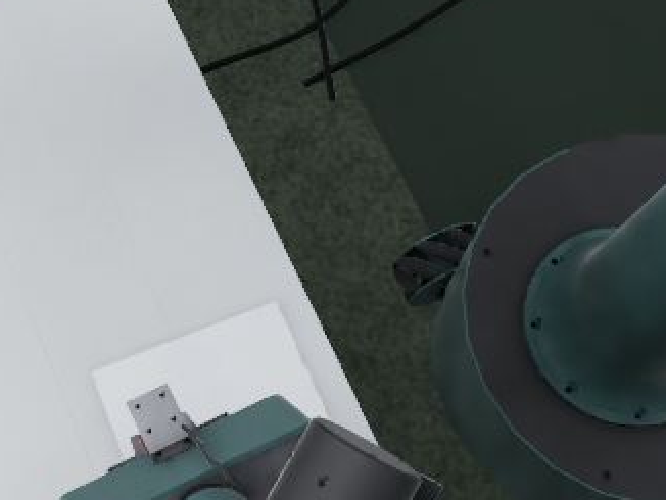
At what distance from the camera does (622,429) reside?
1286 millimetres

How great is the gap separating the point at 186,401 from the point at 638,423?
68.3 cm

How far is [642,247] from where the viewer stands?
1068 millimetres

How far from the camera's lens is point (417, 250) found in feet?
4.966

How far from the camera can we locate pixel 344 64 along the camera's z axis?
67.45 inches

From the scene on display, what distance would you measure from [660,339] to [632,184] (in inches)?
13.09

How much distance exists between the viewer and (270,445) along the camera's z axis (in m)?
0.592

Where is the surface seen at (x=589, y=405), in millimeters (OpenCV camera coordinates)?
(302, 184, 1283)

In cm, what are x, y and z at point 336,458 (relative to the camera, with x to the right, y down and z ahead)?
(0.1, 8.5, 43.7)

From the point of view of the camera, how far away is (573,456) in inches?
49.98

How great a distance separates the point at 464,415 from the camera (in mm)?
1406

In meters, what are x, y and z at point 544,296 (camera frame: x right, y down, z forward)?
(0.254, 0.058, 1.316)

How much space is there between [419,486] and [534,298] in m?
0.886

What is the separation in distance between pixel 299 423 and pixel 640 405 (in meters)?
0.778

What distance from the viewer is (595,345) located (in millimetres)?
1226

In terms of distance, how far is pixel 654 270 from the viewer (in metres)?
1.052

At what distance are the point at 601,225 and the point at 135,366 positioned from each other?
2.514ft
